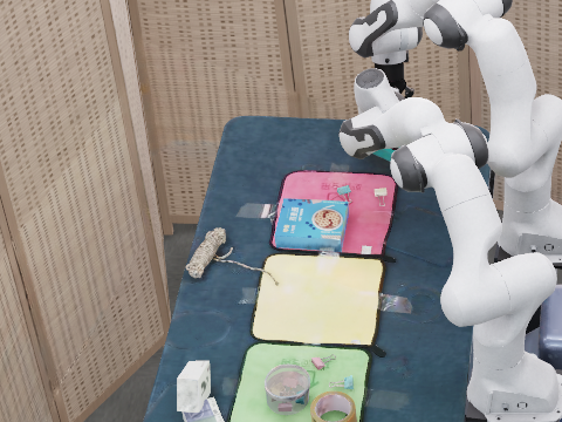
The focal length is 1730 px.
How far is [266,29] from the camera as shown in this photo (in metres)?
4.849

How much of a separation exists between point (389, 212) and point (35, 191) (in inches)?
34.73

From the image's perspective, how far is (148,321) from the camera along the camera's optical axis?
493.1cm

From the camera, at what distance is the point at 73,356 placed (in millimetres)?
4698

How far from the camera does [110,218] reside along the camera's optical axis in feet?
15.081

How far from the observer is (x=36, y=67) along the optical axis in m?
4.125

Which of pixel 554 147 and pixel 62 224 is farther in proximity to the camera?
pixel 62 224

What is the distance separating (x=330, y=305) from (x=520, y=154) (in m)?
0.589

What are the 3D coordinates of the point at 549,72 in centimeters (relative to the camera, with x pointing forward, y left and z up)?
(488.8, -76.1, 39.3)

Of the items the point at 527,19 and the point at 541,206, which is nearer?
the point at 541,206

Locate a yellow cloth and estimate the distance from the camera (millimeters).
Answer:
(341, 298), 4135 millimeters

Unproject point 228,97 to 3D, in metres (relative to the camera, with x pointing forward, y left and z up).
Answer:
(5.038, 0.152, 0.329)

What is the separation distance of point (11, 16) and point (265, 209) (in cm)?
83.5

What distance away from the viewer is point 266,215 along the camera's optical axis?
14.363 feet

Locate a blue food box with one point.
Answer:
(314, 232)

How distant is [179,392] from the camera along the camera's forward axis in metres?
3.832

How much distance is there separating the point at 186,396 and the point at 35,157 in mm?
789

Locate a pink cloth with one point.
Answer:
[374,236]

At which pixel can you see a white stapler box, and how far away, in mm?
(193,373), 3860 mm

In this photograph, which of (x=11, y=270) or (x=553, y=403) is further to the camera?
(x=11, y=270)

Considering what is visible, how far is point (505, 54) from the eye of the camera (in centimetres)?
384.9
